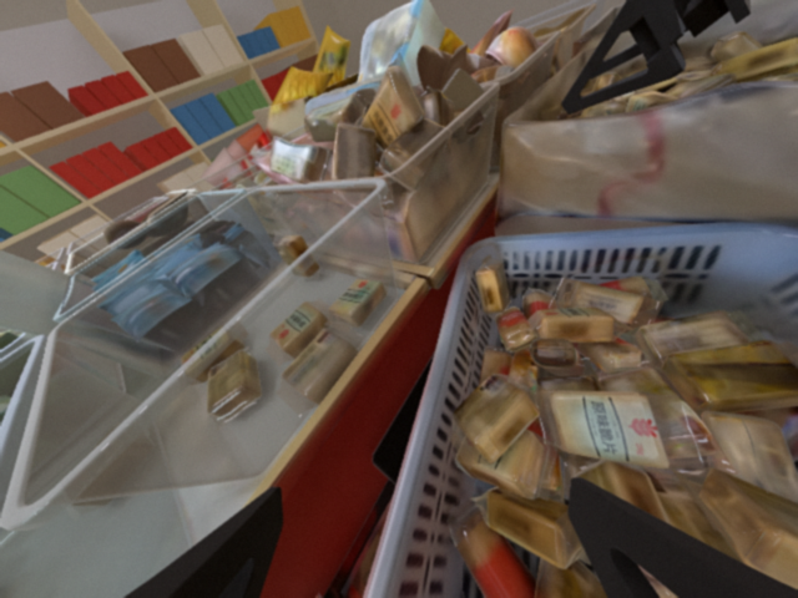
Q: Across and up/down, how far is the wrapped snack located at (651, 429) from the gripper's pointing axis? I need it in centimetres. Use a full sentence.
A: The alignment correction needed for the wrapped snack located at (651, 429) in the gripper's frame is 17.4 centimetres to the right and 4.4 centimetres down.
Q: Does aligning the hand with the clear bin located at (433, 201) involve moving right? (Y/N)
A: Y
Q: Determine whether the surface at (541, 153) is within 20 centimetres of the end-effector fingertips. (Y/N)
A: N
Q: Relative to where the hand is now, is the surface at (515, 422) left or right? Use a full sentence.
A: To reach the surface at (515, 422), the hand has to go right.
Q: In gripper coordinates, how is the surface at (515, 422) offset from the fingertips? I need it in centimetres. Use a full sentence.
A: In the end effector's own frame, reaching the surface at (515, 422) takes a move of 9.7 centimetres to the right, 6.7 centimetres down and 13.3 centimetres forward.
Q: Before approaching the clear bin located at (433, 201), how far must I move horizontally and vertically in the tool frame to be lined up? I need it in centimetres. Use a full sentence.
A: Aligning the claw with the clear bin located at (433, 201) in the tool frame takes 3.6 centimetres to the right and 15.7 centimetres up.
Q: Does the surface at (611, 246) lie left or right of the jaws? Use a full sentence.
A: From the hand's current position, the surface at (611, 246) is to the right.
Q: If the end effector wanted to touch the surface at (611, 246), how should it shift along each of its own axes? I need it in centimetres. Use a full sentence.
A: Measured from the fingertips in the tool frame, the surface at (611, 246) lies 26.0 centimetres to the right, 10.0 centimetres up and 24.0 centimetres forward.
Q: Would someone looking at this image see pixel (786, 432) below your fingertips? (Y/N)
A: N.
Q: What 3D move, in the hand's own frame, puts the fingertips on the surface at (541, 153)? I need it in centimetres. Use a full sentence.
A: Measured from the fingertips in the gripper's frame, the surface at (541, 153) lies 17.9 centimetres to the right, 22.1 centimetres up and 26.8 centimetres forward.
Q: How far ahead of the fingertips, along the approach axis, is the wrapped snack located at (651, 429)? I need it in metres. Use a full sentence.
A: Along the tool axis, the wrapped snack located at (651, 429) sits beyond the tool tip by 0.092 metres.
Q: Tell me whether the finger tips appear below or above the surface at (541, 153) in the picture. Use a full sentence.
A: In the picture, the finger tips are below the surface at (541, 153).
